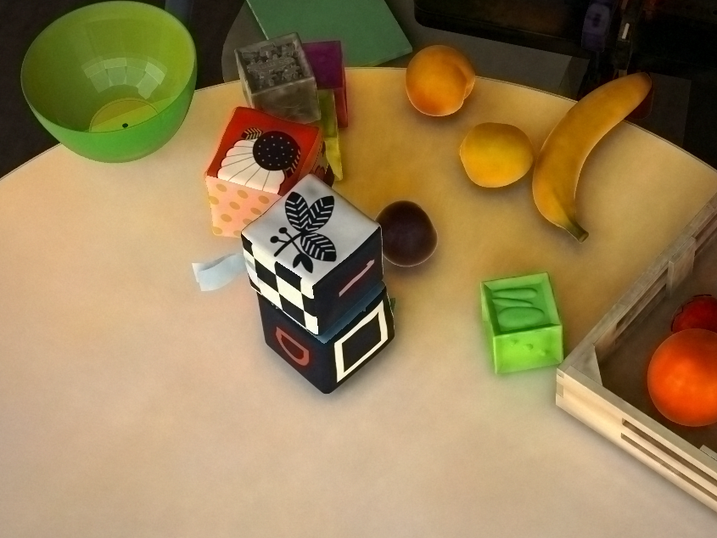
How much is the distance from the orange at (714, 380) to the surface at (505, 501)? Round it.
Best guess: 0.2 m.
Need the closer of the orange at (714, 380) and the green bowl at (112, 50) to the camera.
Looks like the orange.
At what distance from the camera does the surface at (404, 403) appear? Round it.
It's 1.5 m away.
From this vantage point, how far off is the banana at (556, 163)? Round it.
Estimated at 1.5 m.
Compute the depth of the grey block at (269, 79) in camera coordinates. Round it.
Approximately 1.5 m.
